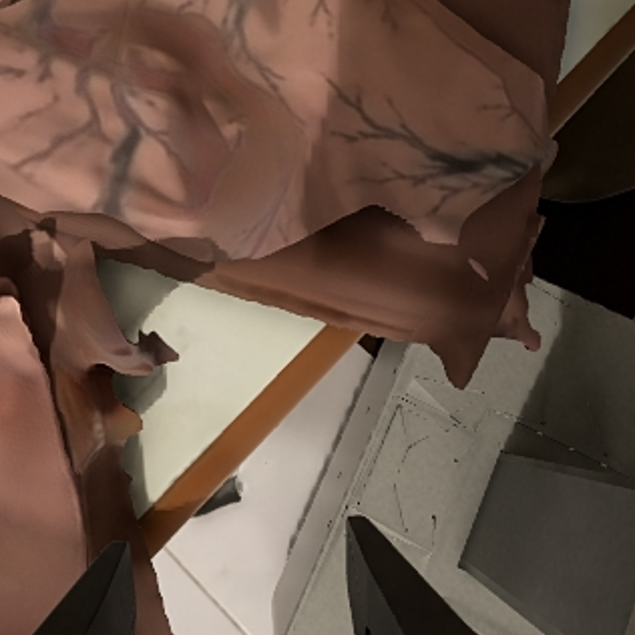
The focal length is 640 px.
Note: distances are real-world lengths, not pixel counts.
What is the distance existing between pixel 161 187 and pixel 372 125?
0.07 metres

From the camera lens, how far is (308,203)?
8.31 inches

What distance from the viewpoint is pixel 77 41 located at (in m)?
0.20

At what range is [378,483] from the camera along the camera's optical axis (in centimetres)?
71.4

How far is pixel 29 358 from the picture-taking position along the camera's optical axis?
0.20 meters

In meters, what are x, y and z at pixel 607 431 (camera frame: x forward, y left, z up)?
(0.744, -0.291, -0.107)

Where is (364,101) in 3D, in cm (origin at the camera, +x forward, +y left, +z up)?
(21.6, -1.6, 7.5)

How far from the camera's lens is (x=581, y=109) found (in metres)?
0.75

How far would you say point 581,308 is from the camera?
759mm

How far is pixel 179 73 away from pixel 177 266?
0.07 m

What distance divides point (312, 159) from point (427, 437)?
1.803 ft

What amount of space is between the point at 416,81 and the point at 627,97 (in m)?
0.58

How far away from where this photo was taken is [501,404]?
0.74 metres

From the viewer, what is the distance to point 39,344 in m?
0.21

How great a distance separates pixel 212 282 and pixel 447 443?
555 mm

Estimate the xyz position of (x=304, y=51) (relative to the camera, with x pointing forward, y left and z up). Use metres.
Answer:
(0.221, 0.005, 0.096)

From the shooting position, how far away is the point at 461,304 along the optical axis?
0.701 ft

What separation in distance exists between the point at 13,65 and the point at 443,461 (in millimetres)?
616
